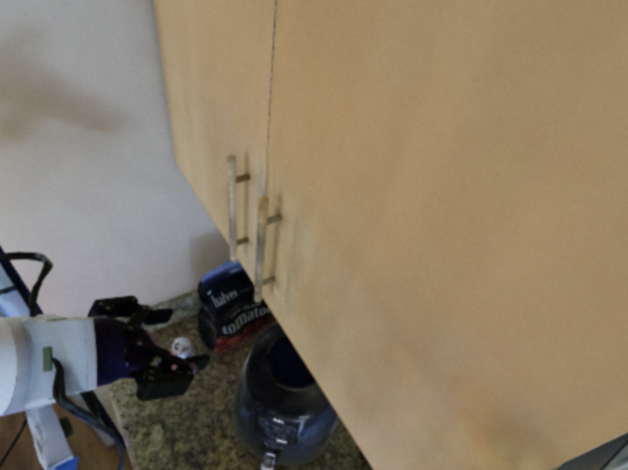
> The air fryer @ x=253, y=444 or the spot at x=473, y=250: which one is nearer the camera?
the spot at x=473, y=250
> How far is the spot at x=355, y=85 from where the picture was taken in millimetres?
321 millimeters
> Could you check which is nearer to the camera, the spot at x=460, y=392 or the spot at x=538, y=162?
the spot at x=538, y=162
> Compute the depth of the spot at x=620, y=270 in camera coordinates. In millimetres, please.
199 millimeters
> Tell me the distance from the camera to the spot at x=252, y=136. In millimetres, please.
516 millimeters
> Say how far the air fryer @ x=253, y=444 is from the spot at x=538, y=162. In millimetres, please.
940 millimeters
